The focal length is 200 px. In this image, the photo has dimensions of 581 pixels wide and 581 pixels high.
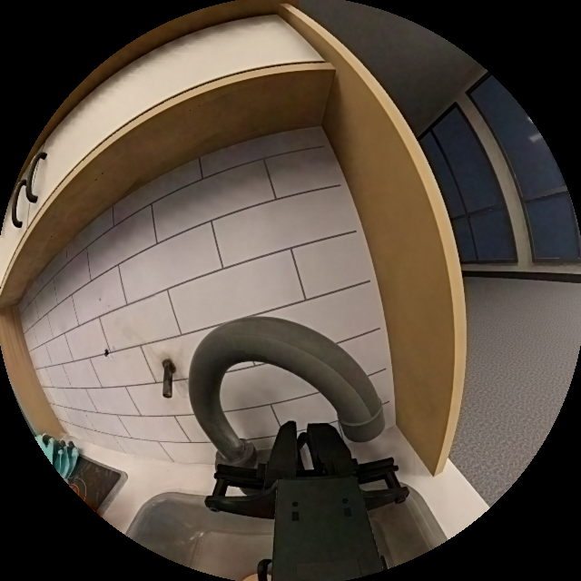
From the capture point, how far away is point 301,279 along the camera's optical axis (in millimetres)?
140

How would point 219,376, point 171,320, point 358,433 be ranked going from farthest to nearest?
point 171,320 > point 219,376 > point 358,433

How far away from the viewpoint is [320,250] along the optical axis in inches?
5.45

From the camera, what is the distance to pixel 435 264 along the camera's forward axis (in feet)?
0.237

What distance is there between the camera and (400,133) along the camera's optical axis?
6.0 cm

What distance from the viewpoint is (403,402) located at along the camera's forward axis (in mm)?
131

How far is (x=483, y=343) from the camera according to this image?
93.7 centimetres

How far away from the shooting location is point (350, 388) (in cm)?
7.1

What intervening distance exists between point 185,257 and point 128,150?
9.3 cm

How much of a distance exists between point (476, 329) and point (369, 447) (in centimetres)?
174.0

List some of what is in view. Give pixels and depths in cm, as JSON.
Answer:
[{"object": "cupboard door", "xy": [199, 79], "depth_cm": 6.6}]

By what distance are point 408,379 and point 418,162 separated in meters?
0.134

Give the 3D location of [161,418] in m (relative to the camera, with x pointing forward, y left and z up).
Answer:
(0.147, 0.130, -0.129)

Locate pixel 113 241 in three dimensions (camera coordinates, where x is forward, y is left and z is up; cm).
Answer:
(13.3, 16.1, 4.5)

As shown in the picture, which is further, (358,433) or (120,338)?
(120,338)

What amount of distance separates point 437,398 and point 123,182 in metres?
0.269

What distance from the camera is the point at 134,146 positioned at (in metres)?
0.083

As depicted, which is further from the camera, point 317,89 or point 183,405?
point 183,405
